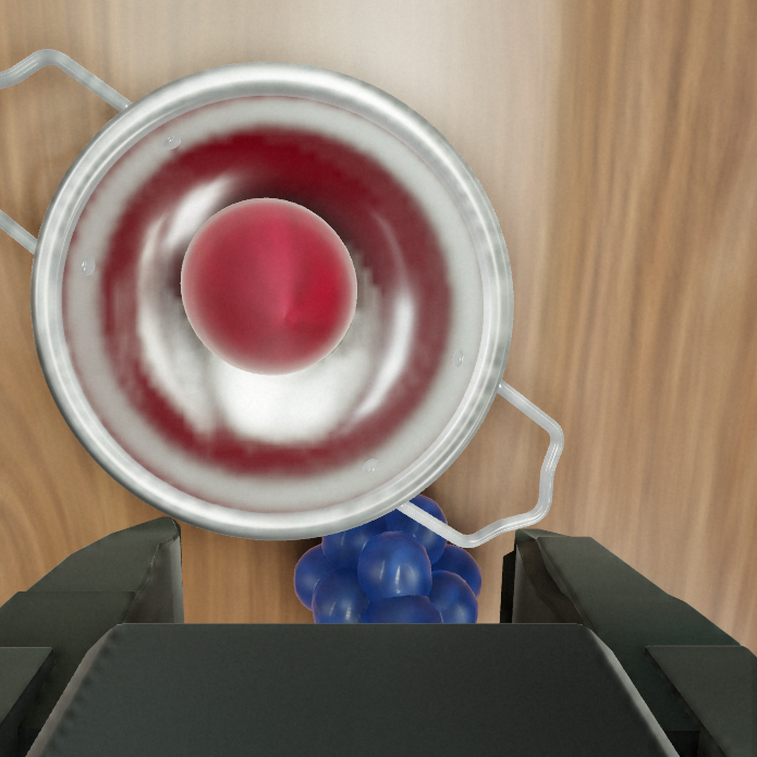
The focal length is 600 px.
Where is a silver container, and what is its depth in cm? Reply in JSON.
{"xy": [413, 282], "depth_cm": 14.6}
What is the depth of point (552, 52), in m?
0.144
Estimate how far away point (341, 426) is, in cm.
15.1
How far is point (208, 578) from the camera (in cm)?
16.7
